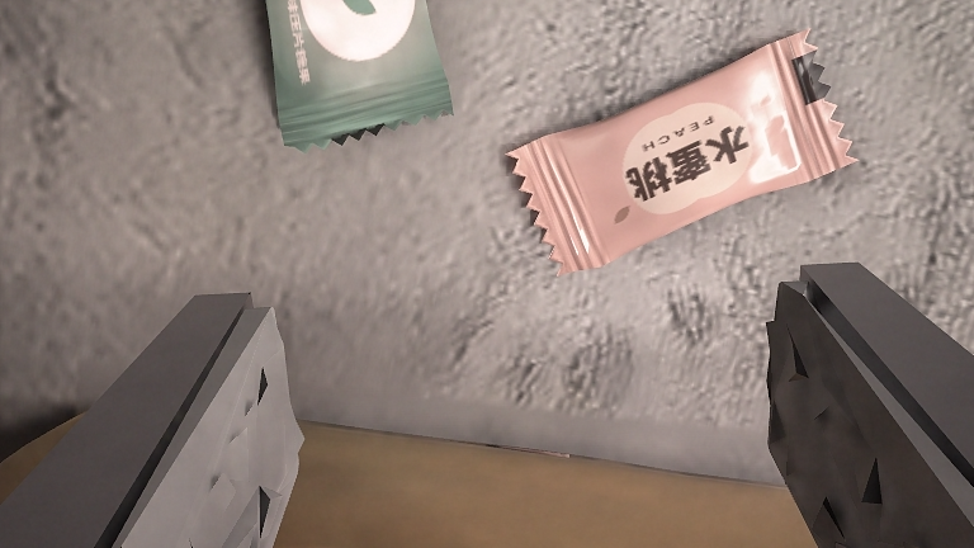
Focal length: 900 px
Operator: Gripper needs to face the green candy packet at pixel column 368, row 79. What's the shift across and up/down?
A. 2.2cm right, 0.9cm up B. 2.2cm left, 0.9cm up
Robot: B. 2.2cm left, 0.9cm up
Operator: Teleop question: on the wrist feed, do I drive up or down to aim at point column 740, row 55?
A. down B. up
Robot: B. up
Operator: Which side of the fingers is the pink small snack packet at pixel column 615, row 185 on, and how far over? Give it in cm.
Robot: 1.7cm right
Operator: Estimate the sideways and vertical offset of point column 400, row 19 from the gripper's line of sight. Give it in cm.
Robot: 1.7cm left, 1.8cm up
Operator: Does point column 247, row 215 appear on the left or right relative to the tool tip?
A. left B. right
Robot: A. left
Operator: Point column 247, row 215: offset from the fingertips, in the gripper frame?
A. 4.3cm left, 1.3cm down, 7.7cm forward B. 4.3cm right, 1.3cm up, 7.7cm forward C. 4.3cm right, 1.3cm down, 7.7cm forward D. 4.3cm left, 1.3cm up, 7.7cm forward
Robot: A. 4.3cm left, 1.3cm down, 7.7cm forward
